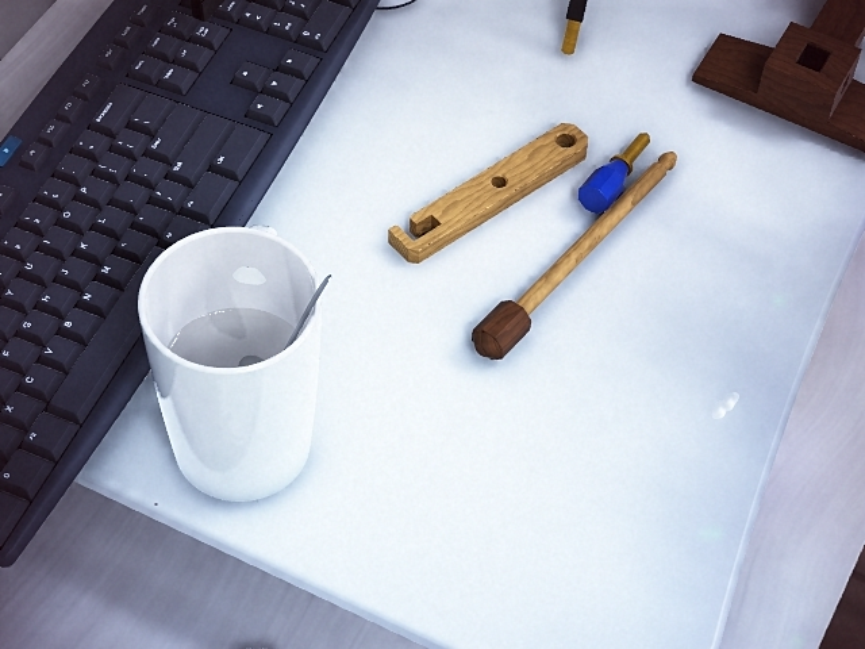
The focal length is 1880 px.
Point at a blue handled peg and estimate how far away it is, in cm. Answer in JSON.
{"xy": [604, 177], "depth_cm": 104.3}
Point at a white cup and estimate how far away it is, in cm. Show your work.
Position in the image: (210, 399)
Edge pixels: (148, 363), (318, 363)
Apparent size = 318 - 148 = 170 px
True size ≈ 7.8 cm
Distance = focal length · true size / apparent size = 1880 · 7.8 / 170 = 86.3 cm
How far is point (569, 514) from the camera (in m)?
0.939
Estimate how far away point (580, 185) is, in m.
1.065
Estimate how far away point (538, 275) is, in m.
1.027
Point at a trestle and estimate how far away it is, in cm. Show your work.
Position in the image: (795, 81)
Edge pixels: (692, 76), (853, 76)
Apparent size = 853 - 692 = 161 px
True size ≈ 9.3 cm
Distance = focal length · true size / apparent size = 1880 · 9.3 / 161 = 108.6 cm
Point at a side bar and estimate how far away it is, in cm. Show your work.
Position in the image: (454, 223)
Edge pixels: (478, 174), (501, 211)
Apparent size = √((501 - 478)² + (211 - 174)²) = 44 px
True size ≈ 2.4 cm
Distance = focal length · true size / apparent size = 1880 · 2.4 / 44 = 102.5 cm
